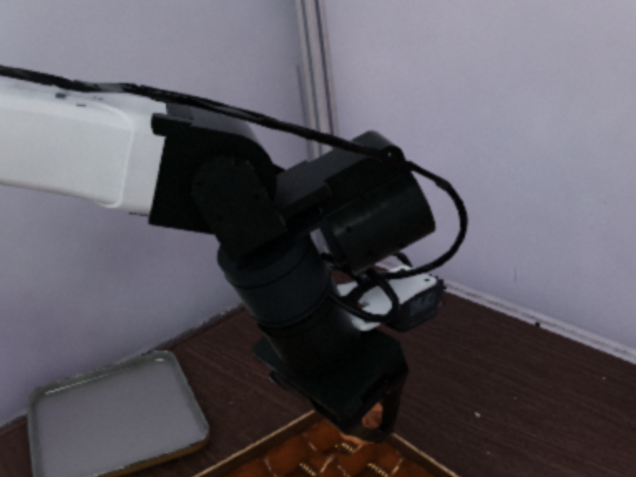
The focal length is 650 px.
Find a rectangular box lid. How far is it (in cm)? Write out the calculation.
Pixel: (166, 413)
Opposite edges: (29, 446), (194, 396)
Size in the image = √((194 − 29)² + (446 − 396)²) = 172 px
Real size ≈ 19.3 cm
Distance = focal length × real size / size in the image = 650 × 19.3 / 172 = 72.9 cm
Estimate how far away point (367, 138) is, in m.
0.38
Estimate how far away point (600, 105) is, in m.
0.61
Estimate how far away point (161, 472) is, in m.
0.61
